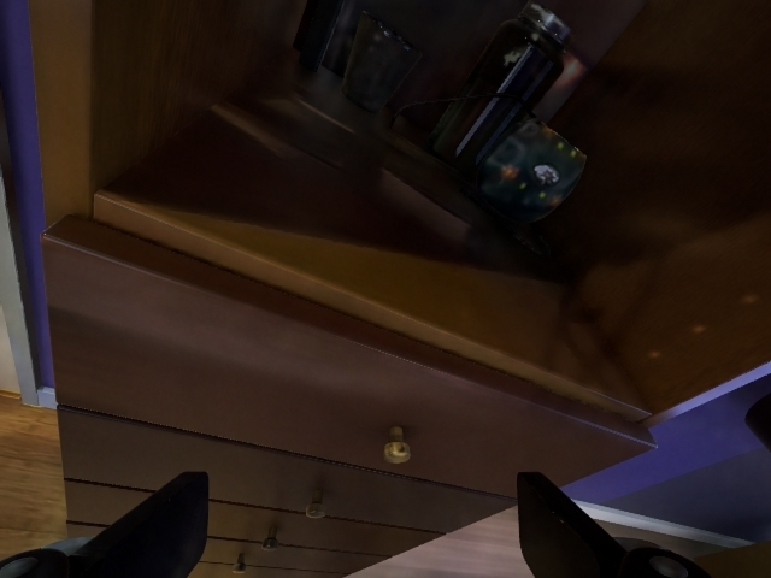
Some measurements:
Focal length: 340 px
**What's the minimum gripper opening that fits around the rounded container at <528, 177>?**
0.096 meters

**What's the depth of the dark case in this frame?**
0.379 meters

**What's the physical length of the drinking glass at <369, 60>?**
0.094 meters

